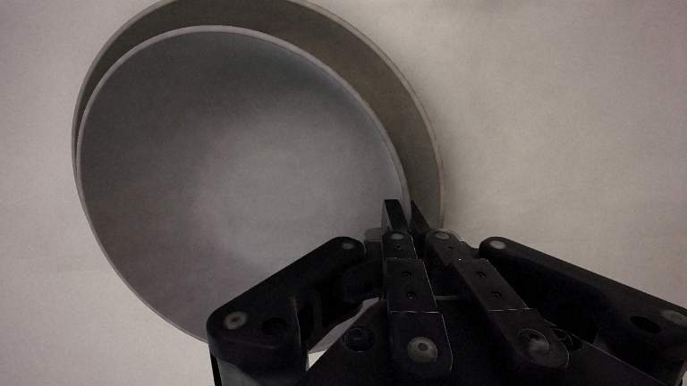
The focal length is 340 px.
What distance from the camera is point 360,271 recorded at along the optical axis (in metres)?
0.117

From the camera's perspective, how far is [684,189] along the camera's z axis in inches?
7.78

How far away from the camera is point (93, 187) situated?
0.180 meters

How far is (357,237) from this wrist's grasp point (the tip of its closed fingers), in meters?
0.050

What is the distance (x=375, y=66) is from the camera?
6.88 inches

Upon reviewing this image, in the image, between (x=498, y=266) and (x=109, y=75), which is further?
(x=109, y=75)

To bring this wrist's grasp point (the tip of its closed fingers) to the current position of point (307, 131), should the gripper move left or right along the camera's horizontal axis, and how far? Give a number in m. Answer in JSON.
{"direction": "left", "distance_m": 0.049}

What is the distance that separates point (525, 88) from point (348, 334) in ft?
0.572

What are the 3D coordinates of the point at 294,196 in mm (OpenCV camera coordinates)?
(-32, 2, 225)

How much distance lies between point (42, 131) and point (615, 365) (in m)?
0.336

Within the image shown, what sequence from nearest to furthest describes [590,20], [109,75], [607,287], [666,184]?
[607,287] → [109,75] → [590,20] → [666,184]

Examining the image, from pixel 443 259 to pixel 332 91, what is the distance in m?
0.109

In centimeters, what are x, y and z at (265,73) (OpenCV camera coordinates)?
(-4.3, -6.6, 18.9)

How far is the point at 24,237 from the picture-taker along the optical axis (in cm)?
28.4

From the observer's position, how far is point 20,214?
276 millimetres

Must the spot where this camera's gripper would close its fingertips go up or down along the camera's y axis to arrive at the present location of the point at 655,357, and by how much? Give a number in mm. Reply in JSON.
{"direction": "down", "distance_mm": 26}

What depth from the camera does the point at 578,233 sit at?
0.215 meters

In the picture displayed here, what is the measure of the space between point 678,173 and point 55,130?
1.315 ft

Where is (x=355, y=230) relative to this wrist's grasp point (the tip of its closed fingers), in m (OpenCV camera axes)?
(-0.020, 0.011, 0.045)

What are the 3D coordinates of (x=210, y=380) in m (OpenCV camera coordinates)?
(-0.120, 0.169, 0.310)

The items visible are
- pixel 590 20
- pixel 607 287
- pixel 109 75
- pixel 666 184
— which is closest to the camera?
pixel 607 287

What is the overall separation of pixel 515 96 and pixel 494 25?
4.0cm

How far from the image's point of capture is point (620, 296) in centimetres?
9.5

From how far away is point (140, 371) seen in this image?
31.9 centimetres

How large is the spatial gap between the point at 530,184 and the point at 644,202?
0.215 feet

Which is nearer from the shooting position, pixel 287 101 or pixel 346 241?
pixel 346 241

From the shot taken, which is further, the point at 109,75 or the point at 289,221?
the point at 289,221
